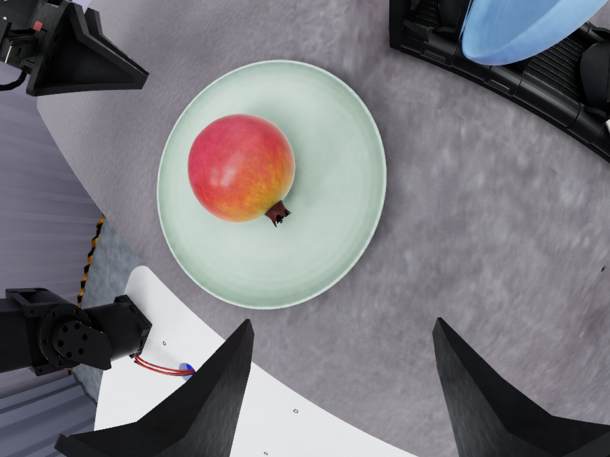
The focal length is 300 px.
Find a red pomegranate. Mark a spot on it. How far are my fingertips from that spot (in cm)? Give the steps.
Where the fingertips would meet: pixel (344, 332), depth ≈ 11.0 cm
Red pomegranate: pixel (235, 164), depth ≈ 16.8 cm
Forward = object depth - fingertip depth = 16.8 - 11.0 = 5.8 cm
Right of the fingertips ≈ -6.3 cm
Down from the fingertips ≈ -7.4 cm
Total distance = sqrt(forward^2 + right^2 + down^2) = sqrt(5.8^2 + (-6.3)^2 + (-7.4)^2) = 11.3 cm
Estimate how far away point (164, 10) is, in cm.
30.8
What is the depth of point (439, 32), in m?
0.200
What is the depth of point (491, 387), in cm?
7.0
